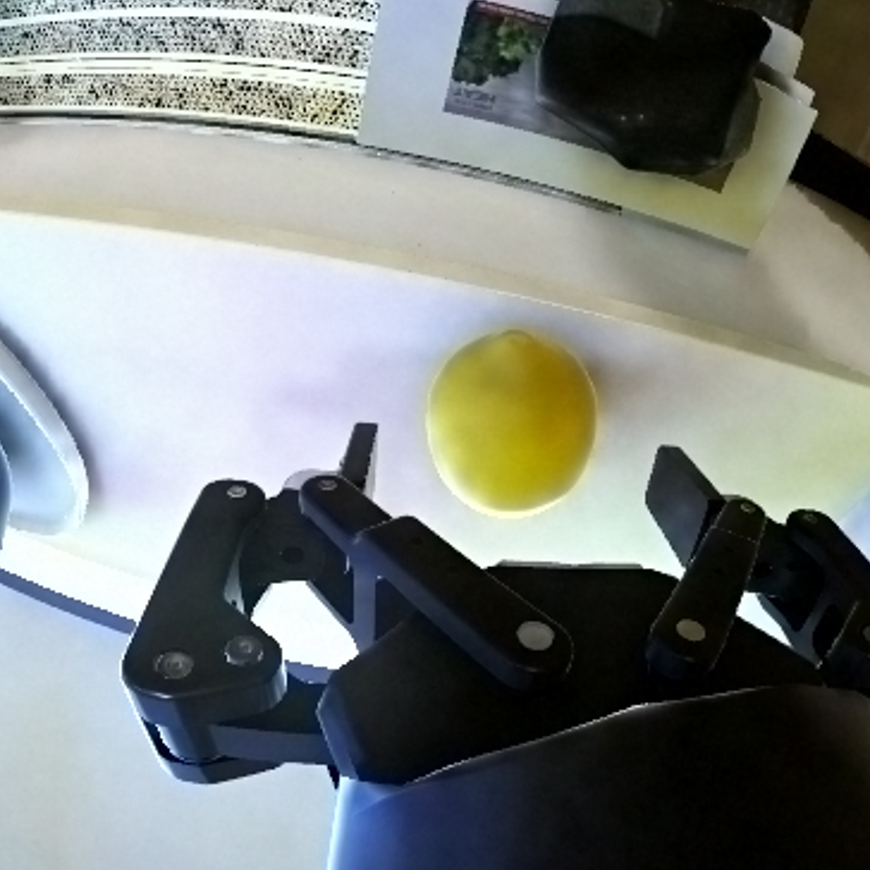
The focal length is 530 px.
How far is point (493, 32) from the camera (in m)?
0.275
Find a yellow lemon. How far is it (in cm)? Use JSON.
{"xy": [488, 443], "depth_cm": 16.9}
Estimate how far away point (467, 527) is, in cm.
30.8
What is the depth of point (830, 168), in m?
0.858
